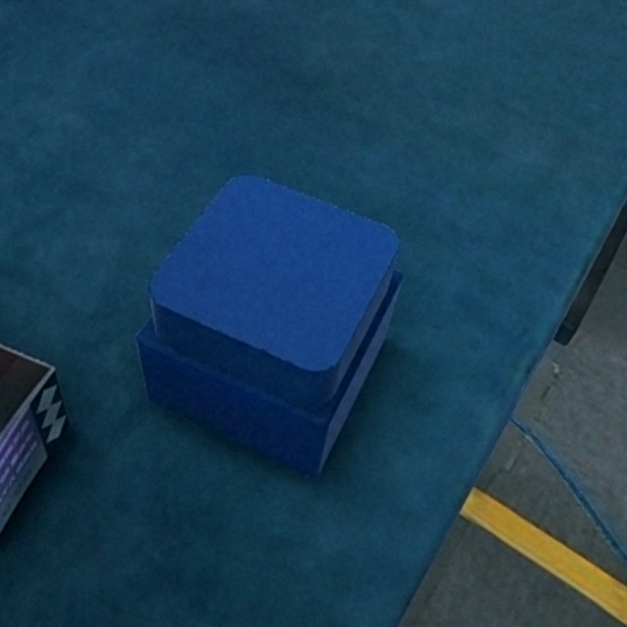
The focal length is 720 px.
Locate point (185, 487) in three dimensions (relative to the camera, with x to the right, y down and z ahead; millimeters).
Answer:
(-41, 55, 229)

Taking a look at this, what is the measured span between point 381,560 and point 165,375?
8.7 cm

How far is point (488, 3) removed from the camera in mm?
418

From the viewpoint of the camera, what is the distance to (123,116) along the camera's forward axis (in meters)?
0.332

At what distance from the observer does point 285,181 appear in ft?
1.035

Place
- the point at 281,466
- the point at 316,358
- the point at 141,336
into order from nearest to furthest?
the point at 316,358, the point at 141,336, the point at 281,466

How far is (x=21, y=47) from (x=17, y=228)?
0.413 ft

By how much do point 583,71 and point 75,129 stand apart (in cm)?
26.4

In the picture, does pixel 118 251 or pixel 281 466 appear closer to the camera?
pixel 281 466

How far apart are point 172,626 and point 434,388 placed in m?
0.117

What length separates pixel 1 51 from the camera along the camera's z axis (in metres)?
0.353

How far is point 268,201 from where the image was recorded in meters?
0.226

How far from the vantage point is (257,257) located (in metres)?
0.212

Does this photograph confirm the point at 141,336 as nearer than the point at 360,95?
Yes

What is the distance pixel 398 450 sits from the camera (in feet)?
0.799

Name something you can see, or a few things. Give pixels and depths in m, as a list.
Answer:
- blue block [260,332]: 0.197 m

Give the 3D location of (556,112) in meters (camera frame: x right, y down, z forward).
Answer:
(0.122, -0.101, 0.361)

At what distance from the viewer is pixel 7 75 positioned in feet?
1.125
